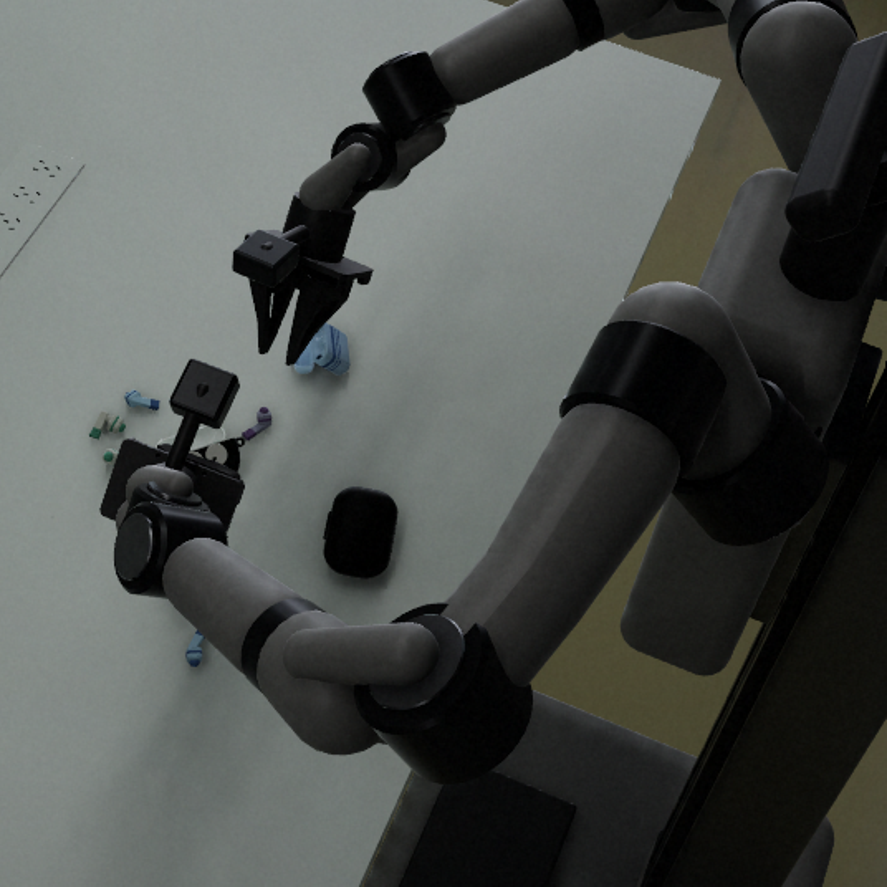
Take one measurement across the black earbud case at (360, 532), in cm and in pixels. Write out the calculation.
Real span ≈ 6.1 cm
Edge pixels: (326, 525), (393, 539)
Span in pixels = √((393 − 326)² + (539 − 525)²) = 68 px
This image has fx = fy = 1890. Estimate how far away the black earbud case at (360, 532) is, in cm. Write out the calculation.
Depth = focal length × real span ÷ span in pixels = 1890 × 6.1 ÷ 68 = 169.5 cm
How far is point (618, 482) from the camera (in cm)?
110.7
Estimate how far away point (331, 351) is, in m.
1.799
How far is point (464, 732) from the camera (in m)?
1.058
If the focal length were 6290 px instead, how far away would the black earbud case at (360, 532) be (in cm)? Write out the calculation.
Depth = focal length × real span ÷ span in pixels = 6290 × 6.1 ÷ 68 = 564.2 cm
